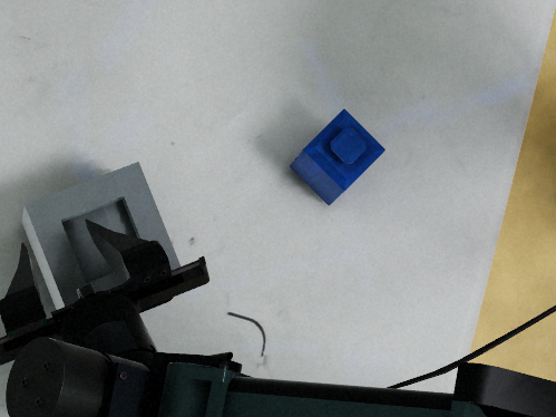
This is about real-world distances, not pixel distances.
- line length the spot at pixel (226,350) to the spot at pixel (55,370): 0.30 m
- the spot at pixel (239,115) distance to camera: 1.67 m
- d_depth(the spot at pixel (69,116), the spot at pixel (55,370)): 0.30 m
